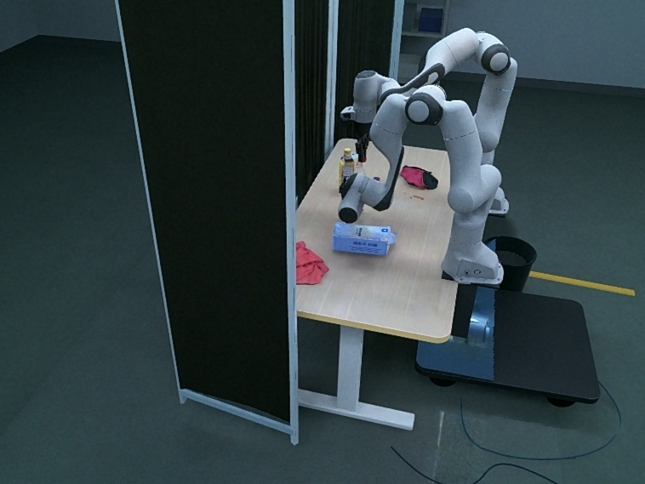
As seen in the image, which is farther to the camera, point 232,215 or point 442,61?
point 442,61

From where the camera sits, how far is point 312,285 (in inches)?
84.84

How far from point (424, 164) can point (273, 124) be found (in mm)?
1457

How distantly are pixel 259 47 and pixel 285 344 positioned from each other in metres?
0.978

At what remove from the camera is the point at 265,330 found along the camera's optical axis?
206.6 cm

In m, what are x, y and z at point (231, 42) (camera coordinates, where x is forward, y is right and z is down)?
(1.559, -0.232, -0.507)

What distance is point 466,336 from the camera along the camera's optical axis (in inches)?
91.70

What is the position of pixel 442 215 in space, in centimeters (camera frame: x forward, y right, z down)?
(256.0, 49.8, -11.0)

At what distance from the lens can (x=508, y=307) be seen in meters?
2.830

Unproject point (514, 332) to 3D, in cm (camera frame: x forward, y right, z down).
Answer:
(269.1, 84.1, 39.5)

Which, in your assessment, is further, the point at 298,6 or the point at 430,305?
the point at 298,6

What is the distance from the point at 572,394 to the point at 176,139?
1.772 metres

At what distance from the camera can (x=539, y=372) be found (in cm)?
249.5

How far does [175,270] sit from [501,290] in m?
1.608

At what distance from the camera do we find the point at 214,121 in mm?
1704

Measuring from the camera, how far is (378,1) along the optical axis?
10.086ft

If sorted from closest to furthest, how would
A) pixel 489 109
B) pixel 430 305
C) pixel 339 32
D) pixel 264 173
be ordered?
pixel 264 173, pixel 430 305, pixel 489 109, pixel 339 32

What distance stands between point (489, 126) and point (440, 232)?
451 millimetres

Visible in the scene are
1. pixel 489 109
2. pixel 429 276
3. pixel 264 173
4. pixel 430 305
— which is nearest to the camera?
pixel 264 173

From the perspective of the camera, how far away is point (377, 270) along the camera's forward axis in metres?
2.233

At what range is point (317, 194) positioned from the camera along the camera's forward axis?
2.687 m

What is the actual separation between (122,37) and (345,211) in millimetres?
936

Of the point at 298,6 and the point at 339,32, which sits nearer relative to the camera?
the point at 298,6
